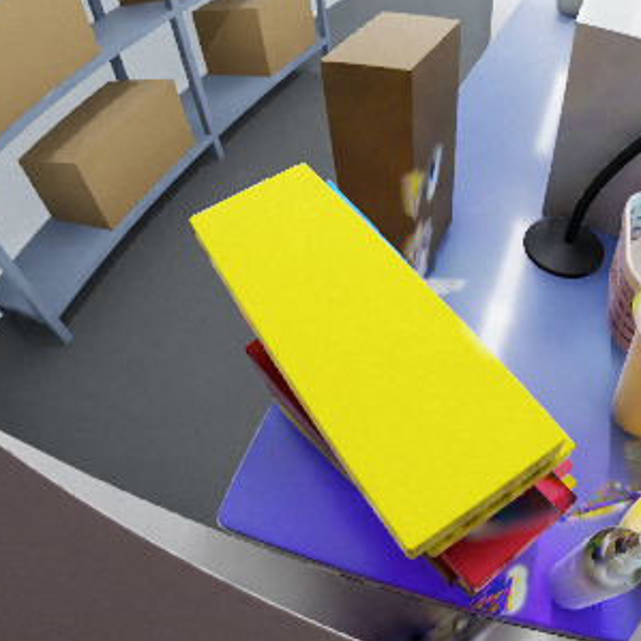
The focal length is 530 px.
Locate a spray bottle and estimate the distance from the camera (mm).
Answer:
(579, 586), 265 mm

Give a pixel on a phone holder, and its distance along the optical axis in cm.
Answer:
(552,256), 51.3 cm

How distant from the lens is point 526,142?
2.170ft

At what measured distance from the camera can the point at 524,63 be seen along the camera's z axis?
81.7 cm

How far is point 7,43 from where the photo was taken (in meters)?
1.145

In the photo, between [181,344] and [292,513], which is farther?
[181,344]

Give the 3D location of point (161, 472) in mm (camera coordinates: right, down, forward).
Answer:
(-421, 377, 1298)

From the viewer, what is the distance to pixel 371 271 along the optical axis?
26.1 cm

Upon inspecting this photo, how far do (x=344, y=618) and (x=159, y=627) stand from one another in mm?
253

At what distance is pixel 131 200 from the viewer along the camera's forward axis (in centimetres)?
178.4

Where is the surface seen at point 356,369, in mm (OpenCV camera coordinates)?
(16, 21, 227)

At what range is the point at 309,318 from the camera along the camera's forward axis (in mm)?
249

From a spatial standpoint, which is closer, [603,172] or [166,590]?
[166,590]

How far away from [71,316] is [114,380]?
0.381 meters

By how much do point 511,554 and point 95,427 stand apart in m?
1.436

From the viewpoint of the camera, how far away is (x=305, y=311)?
0.252 meters

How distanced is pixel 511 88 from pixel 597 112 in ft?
1.194

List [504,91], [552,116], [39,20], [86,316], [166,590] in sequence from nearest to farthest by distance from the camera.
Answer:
[166,590] < [552,116] < [504,91] < [39,20] < [86,316]

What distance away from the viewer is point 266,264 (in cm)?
27.6
